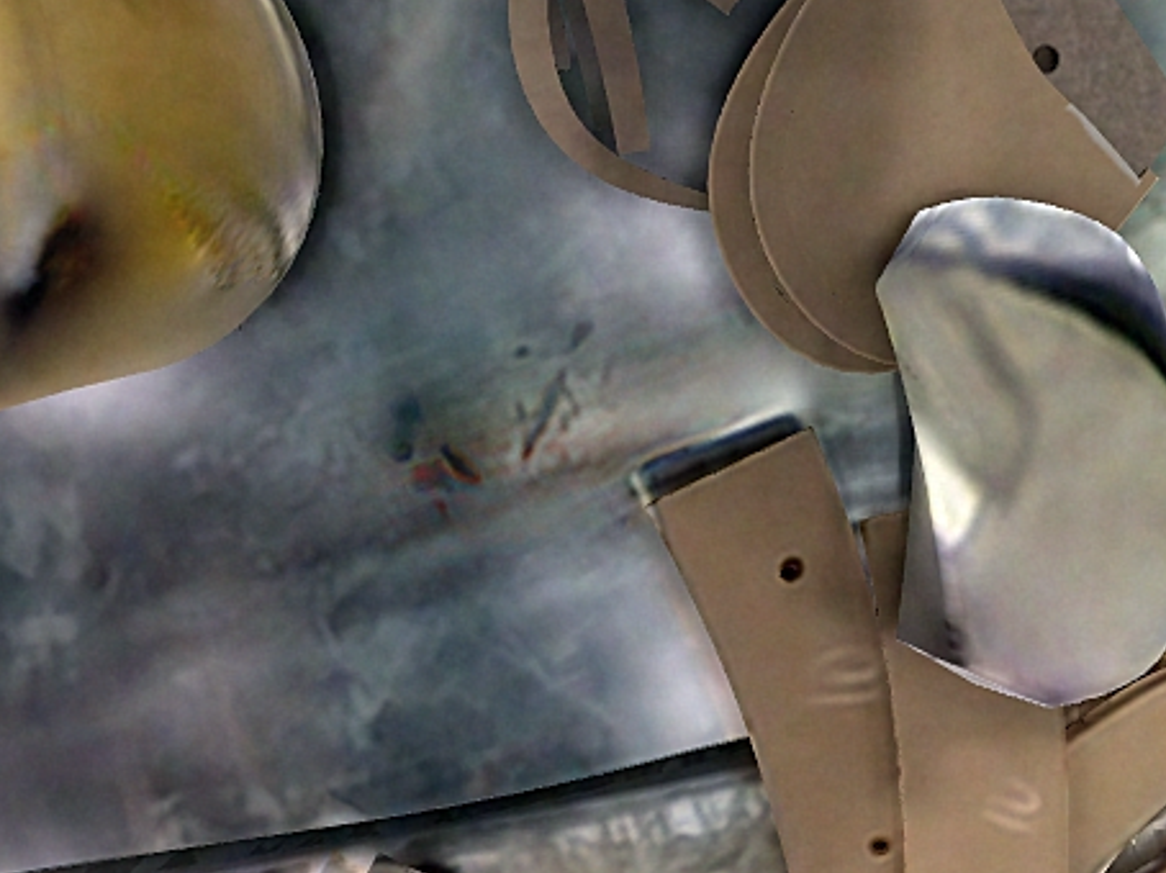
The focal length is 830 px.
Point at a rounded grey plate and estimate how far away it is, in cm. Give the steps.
Pixel: (1105, 424)
Opposite edges: (1030, 203), (1060, 706)
Size in pixels = sqrt((1060 - 1030)**2 + (706 - 203)**2) = 504 px
Physical size ~ 8.2 cm
Depth = focal length * physical size / size in pixels = 830 * 8.2 / 504 = 13.5 cm
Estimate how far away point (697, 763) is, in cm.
18.2
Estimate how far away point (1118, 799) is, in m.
0.166
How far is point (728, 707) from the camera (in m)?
0.169
